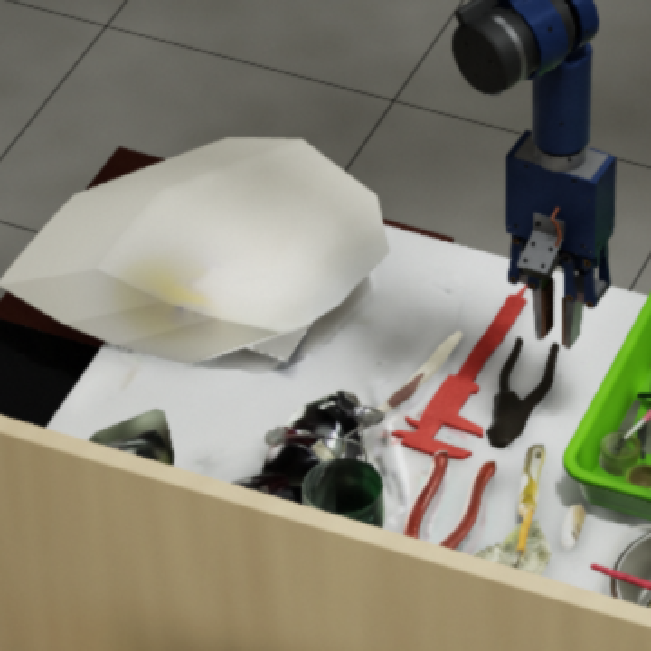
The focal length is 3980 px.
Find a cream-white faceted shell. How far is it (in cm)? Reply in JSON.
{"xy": [178, 270], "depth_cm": 349.8}
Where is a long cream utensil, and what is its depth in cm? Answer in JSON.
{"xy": [438, 358], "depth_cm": 349.3}
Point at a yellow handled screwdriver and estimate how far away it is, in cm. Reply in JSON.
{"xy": [532, 490], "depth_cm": 334.6}
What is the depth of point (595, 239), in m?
3.26
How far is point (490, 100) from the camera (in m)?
4.98
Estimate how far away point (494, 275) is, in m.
3.59
